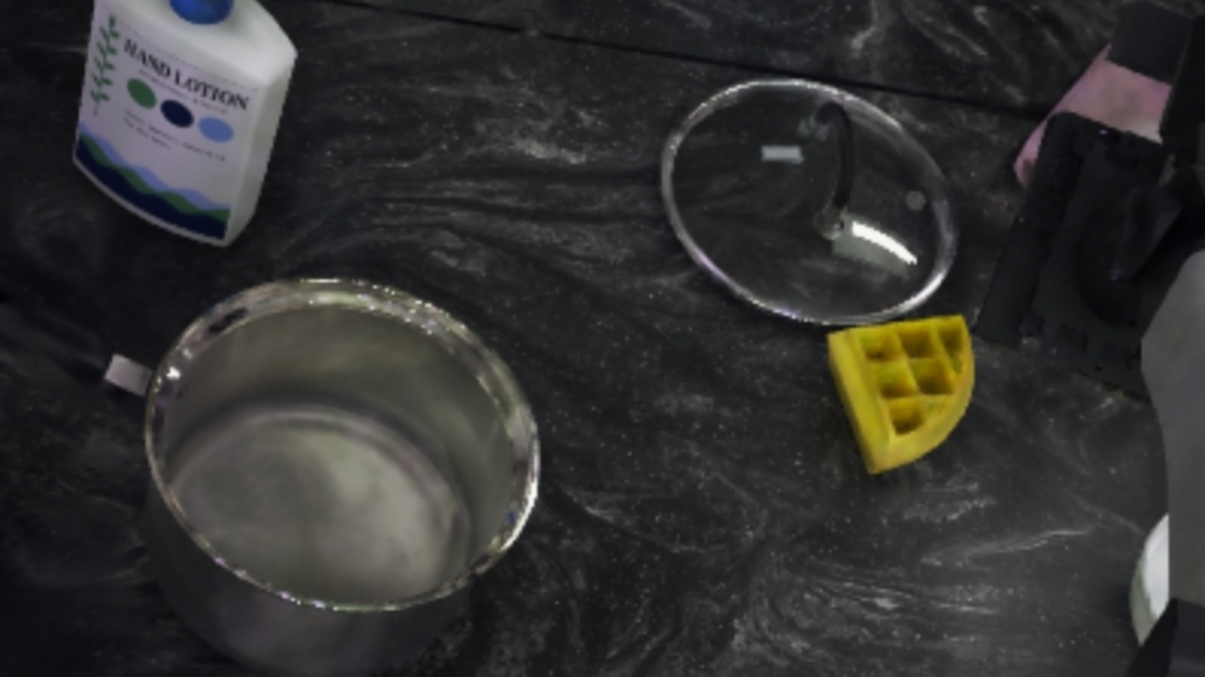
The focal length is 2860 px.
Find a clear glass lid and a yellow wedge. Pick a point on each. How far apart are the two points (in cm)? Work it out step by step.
Clear glass lid: at (775, 174), depth ≈ 154.8 cm
Yellow wedge: at (893, 396), depth ≈ 149.0 cm
Difference in the image plane ≈ 13.2 cm
Depth difference = 154.8 - 149.0 = 5.8 cm
Distance = √(difference in the image plane² + depth difference²) = √(13.2² + 5.8²) = 14.4 cm
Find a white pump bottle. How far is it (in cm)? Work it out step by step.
Pixel: (192, 110)
Opposite edges: (85, 74), (279, 124)
Size in the image = √((279 - 85)² + (124 - 74)²) = 200 px
Real size ≈ 9.9 cm
Distance from the camera = focal length · real size / size in the image = 2860 · 9.9 / 200 = 141.6 cm
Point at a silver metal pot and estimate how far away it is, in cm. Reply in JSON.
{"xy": [329, 435], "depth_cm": 139.8}
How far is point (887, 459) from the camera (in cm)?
146.1
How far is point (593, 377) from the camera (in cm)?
146.9
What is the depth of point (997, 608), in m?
1.46
